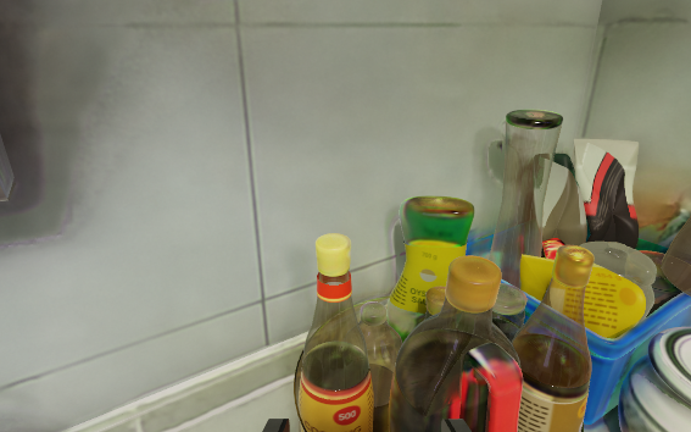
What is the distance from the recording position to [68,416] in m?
0.440

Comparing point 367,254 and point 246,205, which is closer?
point 246,205

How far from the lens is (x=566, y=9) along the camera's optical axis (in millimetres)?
612

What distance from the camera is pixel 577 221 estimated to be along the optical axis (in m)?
0.618

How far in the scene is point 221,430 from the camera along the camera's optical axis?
0.495 metres

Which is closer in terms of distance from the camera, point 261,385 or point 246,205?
point 246,205

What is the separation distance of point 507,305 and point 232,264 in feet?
0.956

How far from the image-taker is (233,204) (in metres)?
0.449

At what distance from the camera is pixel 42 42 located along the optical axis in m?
0.319

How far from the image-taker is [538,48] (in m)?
0.609

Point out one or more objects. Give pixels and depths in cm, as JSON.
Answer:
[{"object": "cooking wine bottle", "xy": [349, 376], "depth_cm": 36.8}, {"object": "food pack", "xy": [613, 186], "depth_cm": 62.6}]

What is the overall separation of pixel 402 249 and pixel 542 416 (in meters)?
0.286

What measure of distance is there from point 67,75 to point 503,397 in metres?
0.398

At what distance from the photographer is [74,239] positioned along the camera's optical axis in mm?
382

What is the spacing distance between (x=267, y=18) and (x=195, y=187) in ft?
0.579

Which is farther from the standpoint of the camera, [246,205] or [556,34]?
[556,34]

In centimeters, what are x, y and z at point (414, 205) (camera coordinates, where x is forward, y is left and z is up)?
(48.5, -8.0, 1.2)

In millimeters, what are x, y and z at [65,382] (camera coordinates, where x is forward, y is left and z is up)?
(425, 272, -161)
